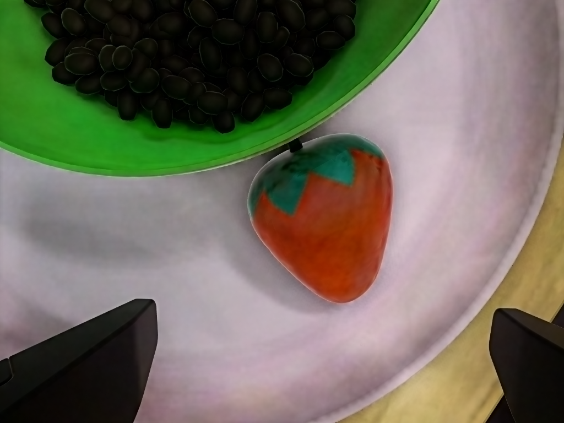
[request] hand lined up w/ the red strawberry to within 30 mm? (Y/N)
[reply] Y
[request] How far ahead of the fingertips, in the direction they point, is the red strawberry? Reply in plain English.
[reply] Around 34 mm to go.
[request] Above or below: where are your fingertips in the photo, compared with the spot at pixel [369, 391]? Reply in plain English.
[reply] In the photo, the fingertips are above the spot at pixel [369, 391].
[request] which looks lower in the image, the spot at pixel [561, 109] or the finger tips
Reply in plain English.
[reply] In the image, the finger tips appear lower than the spot at pixel [561, 109].
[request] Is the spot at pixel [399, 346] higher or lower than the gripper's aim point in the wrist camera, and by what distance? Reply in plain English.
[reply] Move 33 mm down.
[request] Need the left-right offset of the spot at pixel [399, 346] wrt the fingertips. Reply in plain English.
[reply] About 28 mm to the right, I think.
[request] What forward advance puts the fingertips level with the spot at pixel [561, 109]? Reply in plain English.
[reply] About 60 mm along the axis.
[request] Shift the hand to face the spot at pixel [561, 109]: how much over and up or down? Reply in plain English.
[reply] Correction is 74 mm to the right and 40 mm up.
